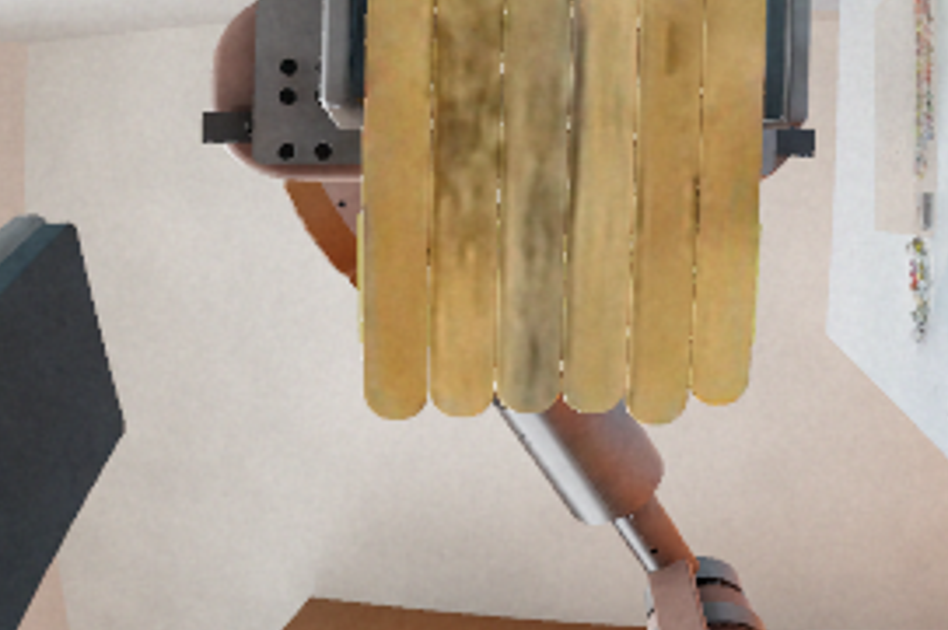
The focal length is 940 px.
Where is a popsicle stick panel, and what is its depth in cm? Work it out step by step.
Pixel: (599, 274)
Edges: (367, 44), (766, 55)
Size in pixels = sqrt((766 - 367)**2 + (55 - 44)**2) = 399 px
Actual size ~ 5.8 cm
Distance = focal length * actual size / size in pixels = 940 * 5.8 / 399 = 13.7 cm
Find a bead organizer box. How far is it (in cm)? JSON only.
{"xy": [897, 183], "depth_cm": 62.6}
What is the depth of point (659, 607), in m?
0.519
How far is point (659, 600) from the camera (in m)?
0.523
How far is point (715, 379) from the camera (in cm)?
14.2
